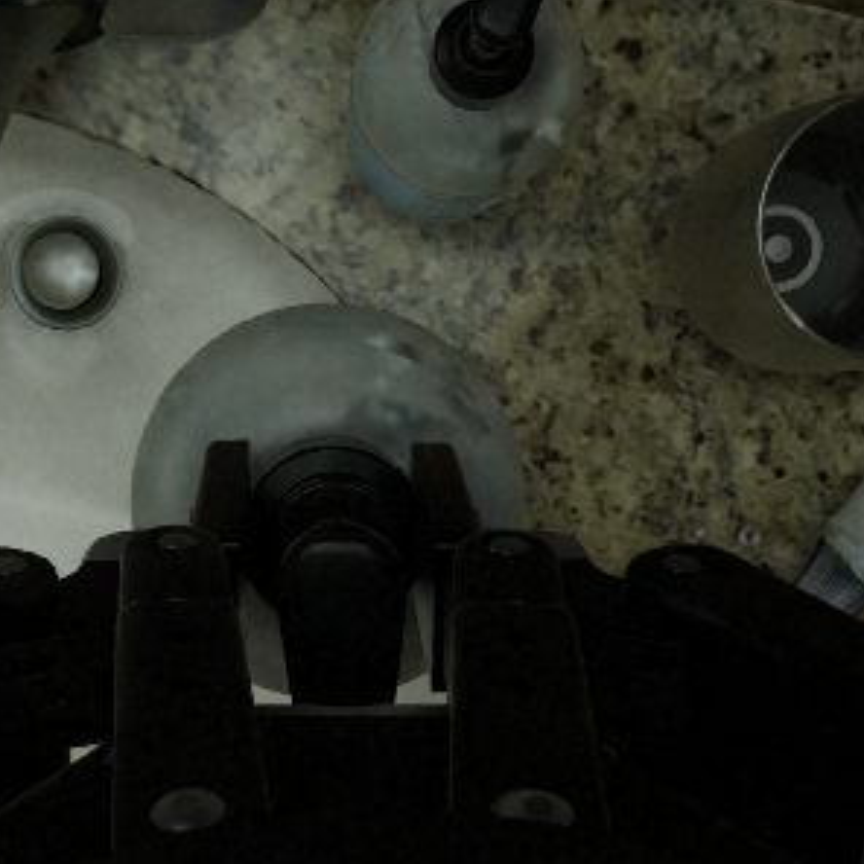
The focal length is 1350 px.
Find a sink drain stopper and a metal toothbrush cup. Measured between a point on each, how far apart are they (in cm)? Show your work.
Sink drain stopper: pixel (62, 284), depth ≈ 64.8 cm
Metal toothbrush cup: pixel (853, 237), depth ≈ 48.3 cm
Offset in the image plane ≈ 31.3 cm
Depth offset = 64.8 - 48.3 = 16.5 cm
Distance = √(offset in the image plane² + depth offset²) = √(31.3² + 16.5²) = 35.4 cm
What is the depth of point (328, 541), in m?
0.151
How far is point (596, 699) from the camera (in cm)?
15.1
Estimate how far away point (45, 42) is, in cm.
45.1
